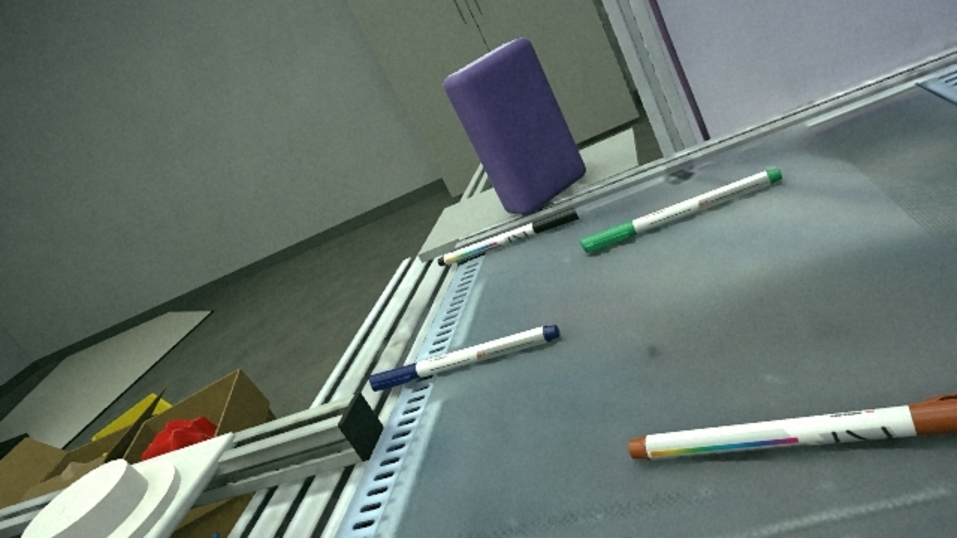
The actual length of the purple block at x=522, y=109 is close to 14.0 cm.
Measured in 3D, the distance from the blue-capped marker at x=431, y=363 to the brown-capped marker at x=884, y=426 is 26.2 cm.
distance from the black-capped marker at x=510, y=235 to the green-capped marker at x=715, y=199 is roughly 18.4 cm
